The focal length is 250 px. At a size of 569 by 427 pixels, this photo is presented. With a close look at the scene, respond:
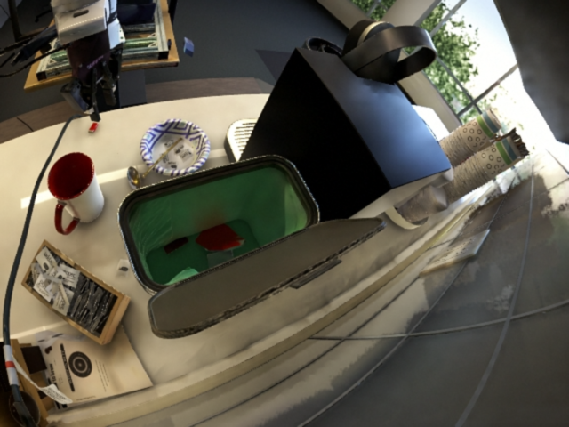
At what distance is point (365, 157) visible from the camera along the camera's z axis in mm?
256

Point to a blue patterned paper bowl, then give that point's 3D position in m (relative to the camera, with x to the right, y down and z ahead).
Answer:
[164, 132], at (-0.271, -0.183, 0.512)

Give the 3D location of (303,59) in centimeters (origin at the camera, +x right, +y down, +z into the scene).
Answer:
(2.5, -20.0, 28.7)

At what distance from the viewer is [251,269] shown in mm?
221

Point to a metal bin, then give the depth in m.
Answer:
(270, 199), 0.419 m

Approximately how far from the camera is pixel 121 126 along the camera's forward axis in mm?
486

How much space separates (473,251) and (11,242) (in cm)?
82.2

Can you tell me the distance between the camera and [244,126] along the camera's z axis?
0.577 metres

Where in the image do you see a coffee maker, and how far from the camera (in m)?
(368,126), 0.270 m

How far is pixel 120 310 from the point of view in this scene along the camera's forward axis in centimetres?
32.3

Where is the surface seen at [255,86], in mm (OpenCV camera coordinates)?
(-256, -1122, 2045)

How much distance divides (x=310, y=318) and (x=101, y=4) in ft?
1.980

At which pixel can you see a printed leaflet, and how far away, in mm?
(72,374), 258 mm

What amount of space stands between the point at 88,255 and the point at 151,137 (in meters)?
0.279

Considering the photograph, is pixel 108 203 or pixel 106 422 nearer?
pixel 106 422

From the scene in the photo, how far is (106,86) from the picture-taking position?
0.340 metres

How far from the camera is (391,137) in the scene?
284 mm

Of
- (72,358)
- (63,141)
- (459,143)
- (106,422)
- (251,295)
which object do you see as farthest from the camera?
(459,143)

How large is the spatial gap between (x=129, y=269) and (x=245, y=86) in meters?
2.005

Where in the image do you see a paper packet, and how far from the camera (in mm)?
(47,263), 268 mm

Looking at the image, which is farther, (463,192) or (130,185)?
(463,192)

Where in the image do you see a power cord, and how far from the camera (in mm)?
(27, 228), 216 mm

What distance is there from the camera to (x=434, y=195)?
57.8cm
